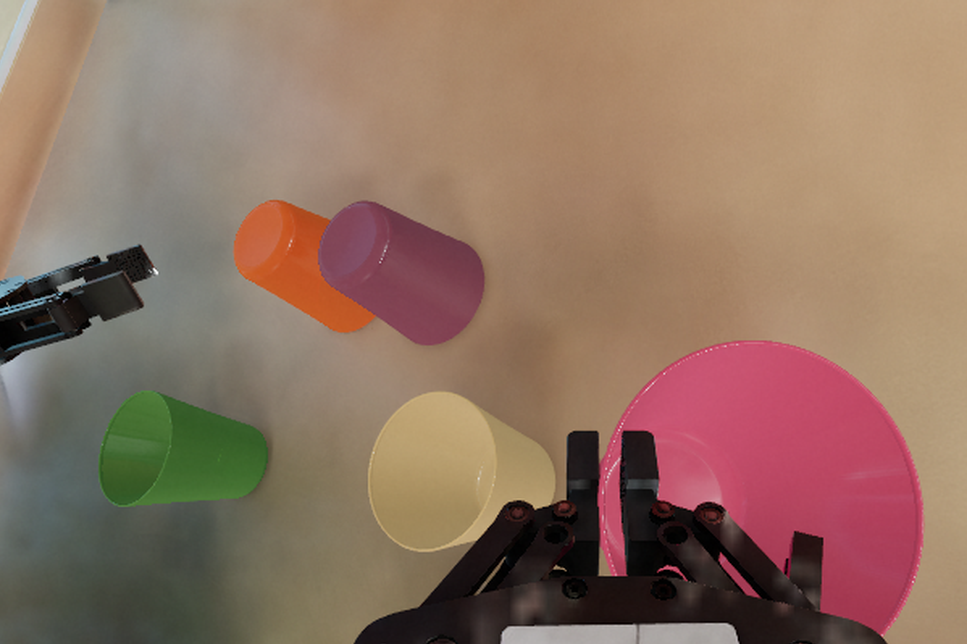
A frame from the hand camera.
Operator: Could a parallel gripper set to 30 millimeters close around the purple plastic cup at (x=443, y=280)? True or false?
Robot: false
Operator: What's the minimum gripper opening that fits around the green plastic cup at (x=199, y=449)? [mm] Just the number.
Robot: 69
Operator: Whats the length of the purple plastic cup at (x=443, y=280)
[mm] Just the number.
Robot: 105
